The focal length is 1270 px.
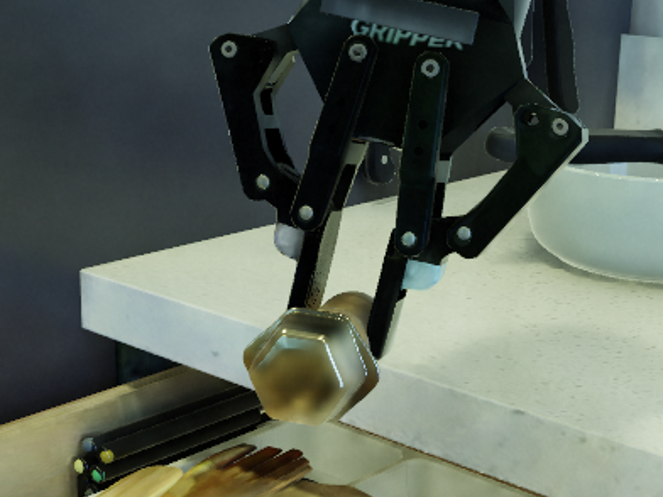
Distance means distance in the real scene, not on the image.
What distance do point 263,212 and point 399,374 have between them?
11.59 inches

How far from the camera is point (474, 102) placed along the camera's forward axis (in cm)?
42.8

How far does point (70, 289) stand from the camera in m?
0.76

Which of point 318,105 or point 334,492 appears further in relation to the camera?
point 318,105

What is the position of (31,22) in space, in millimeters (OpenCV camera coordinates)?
(-166, -125, 710)

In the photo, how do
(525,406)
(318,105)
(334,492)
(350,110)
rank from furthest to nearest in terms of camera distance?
(318,105), (334,492), (525,406), (350,110)

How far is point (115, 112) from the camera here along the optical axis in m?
0.77

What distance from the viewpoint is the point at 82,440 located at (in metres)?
0.74

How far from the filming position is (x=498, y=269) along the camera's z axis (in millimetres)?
783

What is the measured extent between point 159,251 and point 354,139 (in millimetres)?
392

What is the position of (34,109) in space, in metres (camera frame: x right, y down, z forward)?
(-0.167, -0.079, 0.722)

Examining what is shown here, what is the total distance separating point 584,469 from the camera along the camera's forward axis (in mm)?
545

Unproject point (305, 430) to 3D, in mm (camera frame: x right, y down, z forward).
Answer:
(-17, 119, 832)

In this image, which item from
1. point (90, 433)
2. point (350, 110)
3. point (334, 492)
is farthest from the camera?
point (90, 433)

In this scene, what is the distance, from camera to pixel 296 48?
0.45 m

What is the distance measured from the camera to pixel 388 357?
0.62 meters

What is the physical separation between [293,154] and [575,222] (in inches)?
8.80

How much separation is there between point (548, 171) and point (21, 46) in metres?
0.39

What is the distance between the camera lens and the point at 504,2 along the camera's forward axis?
1.363ft

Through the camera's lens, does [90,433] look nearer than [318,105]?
Yes

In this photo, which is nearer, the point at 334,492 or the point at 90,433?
the point at 334,492

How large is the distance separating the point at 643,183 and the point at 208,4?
29.2cm

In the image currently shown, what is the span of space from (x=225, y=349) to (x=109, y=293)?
0.328 ft
